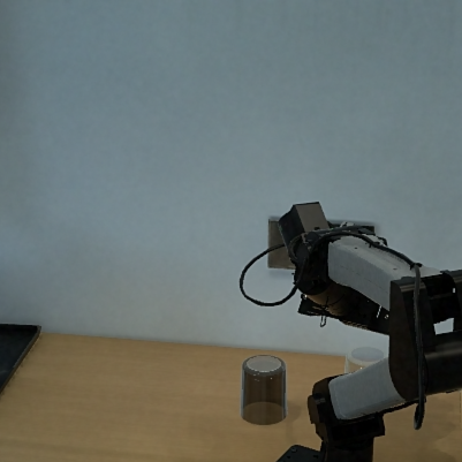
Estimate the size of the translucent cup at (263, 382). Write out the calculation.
Actual size ≈ 10.6 cm
Endpoints: (263, 354), (263, 425)
Apparent size = 425 - 354 = 71 px
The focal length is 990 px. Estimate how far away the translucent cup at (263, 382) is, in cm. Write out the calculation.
Depth = focal length · actual size / apparent size = 990 · 10.6 / 71 = 147.8 cm
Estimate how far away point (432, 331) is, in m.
1.024
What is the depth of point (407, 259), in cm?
109.7
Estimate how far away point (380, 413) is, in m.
1.197
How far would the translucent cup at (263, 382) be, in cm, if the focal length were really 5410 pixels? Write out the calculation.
Depth = focal length · actual size / apparent size = 5410 · 10.6 / 71 = 807.7 cm
